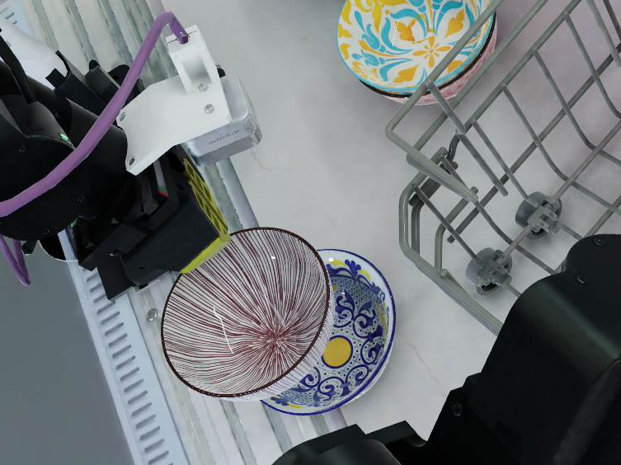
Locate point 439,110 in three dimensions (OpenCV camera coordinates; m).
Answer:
(0.099, -0.093, 1.034)

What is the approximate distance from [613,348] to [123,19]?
0.89 metres

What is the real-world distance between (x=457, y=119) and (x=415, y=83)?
9.16 inches

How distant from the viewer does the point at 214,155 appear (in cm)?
76.9

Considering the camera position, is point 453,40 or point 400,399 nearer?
point 400,399

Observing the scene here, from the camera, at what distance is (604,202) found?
894 millimetres

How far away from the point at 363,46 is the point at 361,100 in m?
0.06

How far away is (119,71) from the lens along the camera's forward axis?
1.16 metres

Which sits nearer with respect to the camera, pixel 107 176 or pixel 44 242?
pixel 107 176

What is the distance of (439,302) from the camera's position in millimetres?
968

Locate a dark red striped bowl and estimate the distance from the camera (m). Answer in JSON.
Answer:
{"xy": [268, 294], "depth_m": 0.875}

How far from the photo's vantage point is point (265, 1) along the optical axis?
1.15m

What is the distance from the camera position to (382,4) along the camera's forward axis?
3.387ft

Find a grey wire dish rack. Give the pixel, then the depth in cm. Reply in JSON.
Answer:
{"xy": [533, 216], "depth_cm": 91.6}

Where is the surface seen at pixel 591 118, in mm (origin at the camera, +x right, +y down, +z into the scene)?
(205, -83, 976)

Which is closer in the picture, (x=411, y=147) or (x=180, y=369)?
(x=411, y=147)

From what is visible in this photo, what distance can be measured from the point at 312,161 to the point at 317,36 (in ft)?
0.38

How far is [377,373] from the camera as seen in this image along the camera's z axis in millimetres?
902

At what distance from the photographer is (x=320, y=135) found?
1.07 meters
